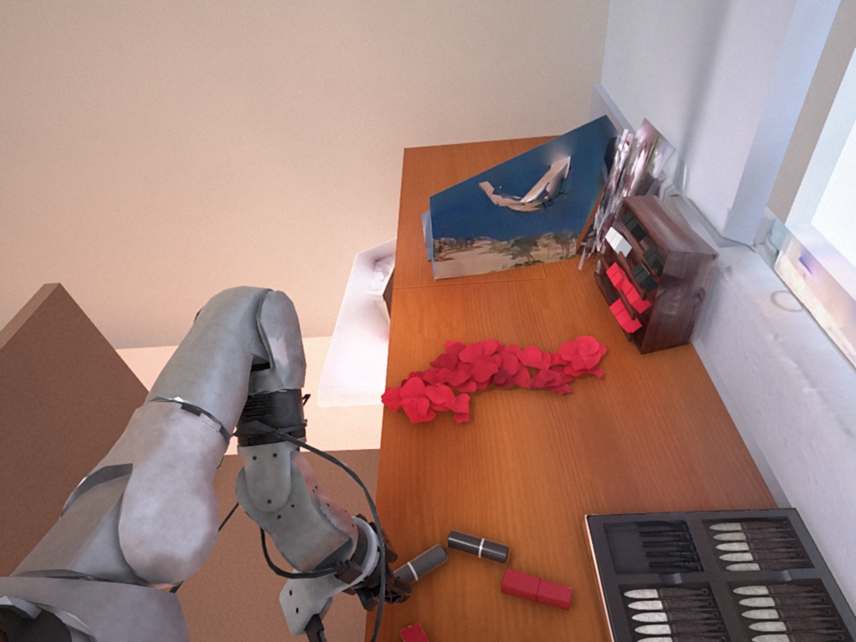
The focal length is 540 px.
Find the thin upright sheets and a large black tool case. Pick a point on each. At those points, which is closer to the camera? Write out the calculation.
Thin upright sheets: pixel (642, 170), depth ≈ 100.9 cm
Large black tool case: pixel (692, 553), depth ≈ 60.5 cm
Depths: 60.5 < 100.9
Closer to the camera: large black tool case
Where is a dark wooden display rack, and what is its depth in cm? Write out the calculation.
Pixel: (654, 296)
Edge pixels: (632, 340), (673, 211)
Size in the image = √((673 - 632)² + (340 - 211)²) = 135 px
True size ≈ 21.3 cm
Distance from the camera = focal length × true size / size in the image = 540 × 21.3 / 135 = 85.2 cm
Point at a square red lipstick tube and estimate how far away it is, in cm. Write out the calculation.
Pixel: (511, 581)
Edge pixels: (502, 579), (570, 599)
Size in the image = √((570 - 502)² + (599 - 579)²) = 71 px
True size ≈ 7.4 cm
Distance from the camera = focal length × true size / size in the image = 540 × 7.4 / 71 = 56.3 cm
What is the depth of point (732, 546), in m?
0.606
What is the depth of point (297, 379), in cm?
47.0
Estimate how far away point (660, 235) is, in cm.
77.3
